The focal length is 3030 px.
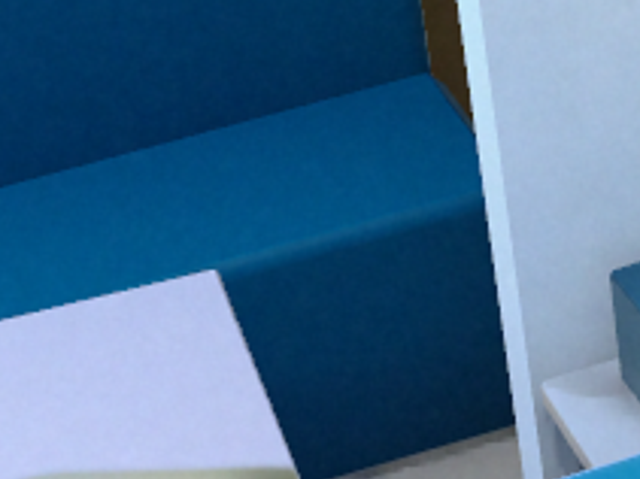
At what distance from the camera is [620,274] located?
3.33 meters

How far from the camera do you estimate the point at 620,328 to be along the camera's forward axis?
3.36m

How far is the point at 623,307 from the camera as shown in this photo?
10.904 feet

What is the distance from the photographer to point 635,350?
332.5 centimetres
